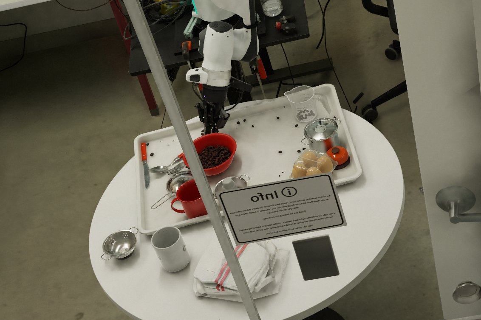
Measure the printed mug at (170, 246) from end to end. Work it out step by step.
True size ≈ 12.2 cm
Endpoints: (161, 228), (181, 269)
Apparent size = √((181 − 161)² + (269 − 228)²) = 46 px
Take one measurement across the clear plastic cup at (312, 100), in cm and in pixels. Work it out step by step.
True size ≈ 10.9 cm
Endpoints: (291, 108), (325, 96)
Apparent size = √((325 − 291)² + (108 − 96)²) = 36 px
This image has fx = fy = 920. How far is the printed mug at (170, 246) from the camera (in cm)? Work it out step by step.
Depth = focal length × true size / apparent size = 920 × 12.2 / 46 = 244.0 cm
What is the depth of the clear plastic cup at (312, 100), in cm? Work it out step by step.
Depth = focal length × true size / apparent size = 920 × 10.9 / 36 = 278.6 cm
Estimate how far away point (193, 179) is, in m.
2.667
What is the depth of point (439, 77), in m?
1.833
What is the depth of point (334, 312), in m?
3.151
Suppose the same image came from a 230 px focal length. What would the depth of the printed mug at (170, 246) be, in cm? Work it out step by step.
Depth = focal length × true size / apparent size = 230 × 12.2 / 46 = 61.0 cm
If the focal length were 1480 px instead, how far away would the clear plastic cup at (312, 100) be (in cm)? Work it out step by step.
Depth = focal length × true size / apparent size = 1480 × 10.9 / 36 = 448.1 cm
